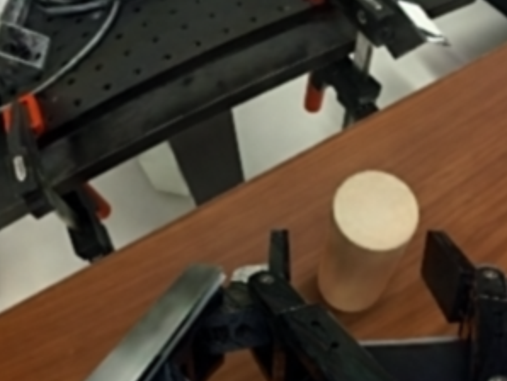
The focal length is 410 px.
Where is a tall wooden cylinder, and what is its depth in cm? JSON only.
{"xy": [390, 220], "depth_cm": 13.8}
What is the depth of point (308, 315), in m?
0.093
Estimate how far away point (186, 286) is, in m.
0.105
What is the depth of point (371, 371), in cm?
7.3
